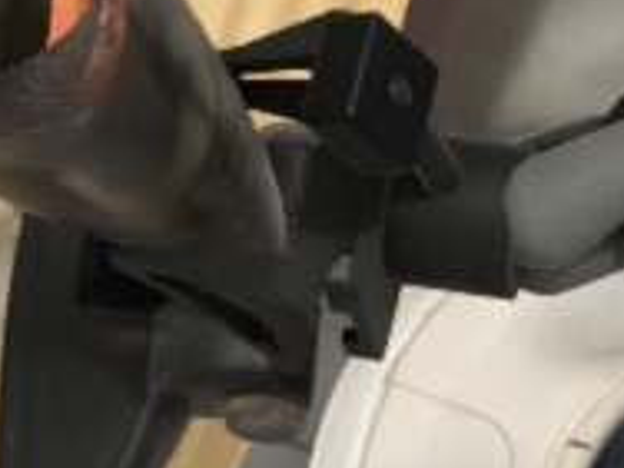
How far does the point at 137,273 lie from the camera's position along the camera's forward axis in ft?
3.085

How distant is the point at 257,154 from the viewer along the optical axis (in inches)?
37.06

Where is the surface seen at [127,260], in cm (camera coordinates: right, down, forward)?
(-6.7, 1.0, 93.1)

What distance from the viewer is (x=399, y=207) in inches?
35.60

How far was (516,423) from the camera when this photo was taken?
1.379 meters

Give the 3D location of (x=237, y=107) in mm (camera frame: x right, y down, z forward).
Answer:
(-27, -45, 921)

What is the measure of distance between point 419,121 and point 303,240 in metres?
0.069

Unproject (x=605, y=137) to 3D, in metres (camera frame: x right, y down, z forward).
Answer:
(0.102, -0.033, 0.890)

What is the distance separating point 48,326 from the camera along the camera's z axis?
101.3cm

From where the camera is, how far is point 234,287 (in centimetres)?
89.7

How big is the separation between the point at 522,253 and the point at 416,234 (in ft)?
0.125

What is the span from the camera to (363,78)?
0.833 meters

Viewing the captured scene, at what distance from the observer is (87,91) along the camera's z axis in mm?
837

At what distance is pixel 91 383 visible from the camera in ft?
3.279

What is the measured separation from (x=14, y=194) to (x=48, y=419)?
0.139 m
